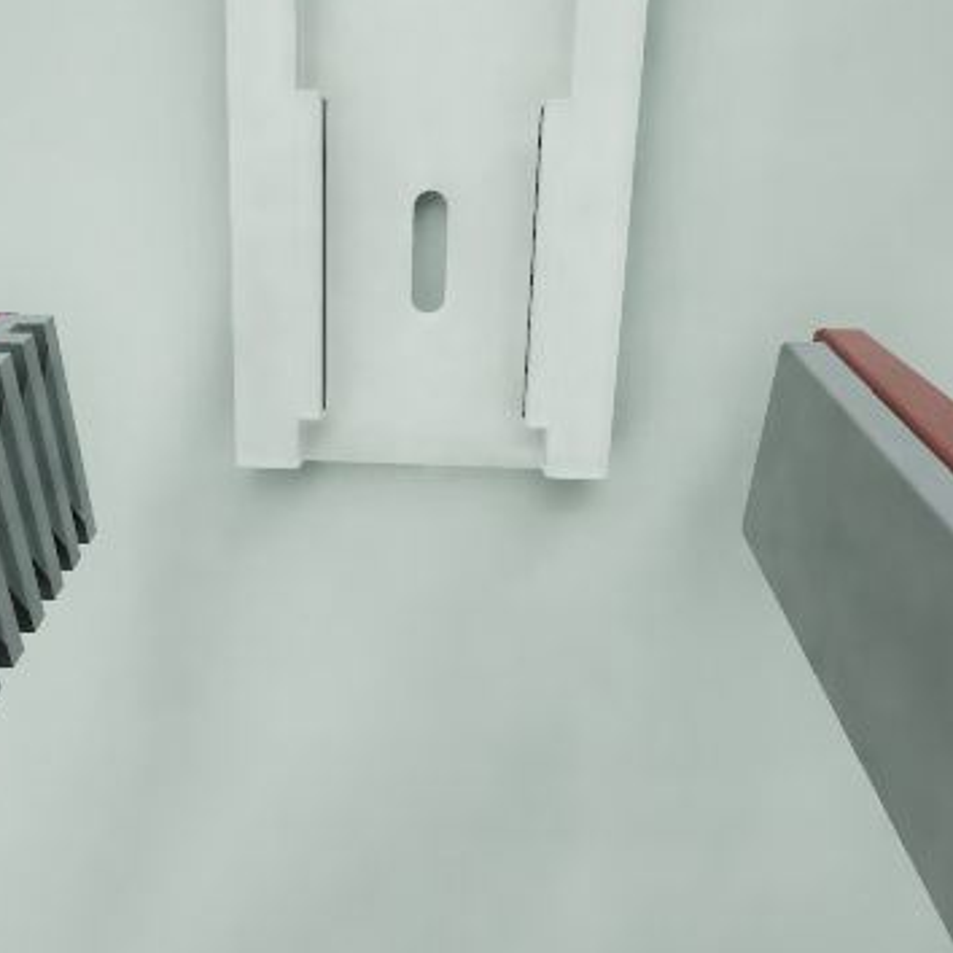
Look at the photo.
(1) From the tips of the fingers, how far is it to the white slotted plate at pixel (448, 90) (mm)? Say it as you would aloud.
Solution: forty millimetres
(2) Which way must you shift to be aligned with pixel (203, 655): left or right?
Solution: left
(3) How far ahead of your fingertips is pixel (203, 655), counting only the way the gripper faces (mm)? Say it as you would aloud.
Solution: nineteen millimetres
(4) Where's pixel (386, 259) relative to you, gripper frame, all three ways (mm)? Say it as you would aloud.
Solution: left: four millimetres / up: six millimetres / forward: twenty-eight millimetres
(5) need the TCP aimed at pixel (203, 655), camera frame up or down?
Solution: down
